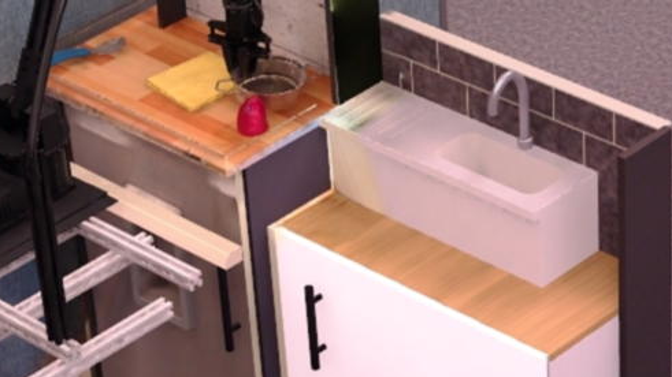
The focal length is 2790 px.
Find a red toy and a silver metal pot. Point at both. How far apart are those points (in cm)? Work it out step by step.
Red toy: pixel (247, 124), depth ≈ 359.4 cm
Silver metal pot: pixel (275, 82), depth ≈ 370.4 cm
Offset across the image ≈ 7.2 cm
Depth offset = 370.4 - 359.4 = 11.0 cm
Distance = sqrt(offset across the image^2 + depth offset^2) = sqrt(7.2^2 + 11.0^2) = 13.1 cm
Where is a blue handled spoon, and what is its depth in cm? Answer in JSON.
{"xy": [106, 45], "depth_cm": 382.4}
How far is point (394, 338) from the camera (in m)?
3.548
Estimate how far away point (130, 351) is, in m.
3.947
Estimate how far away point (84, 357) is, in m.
3.251
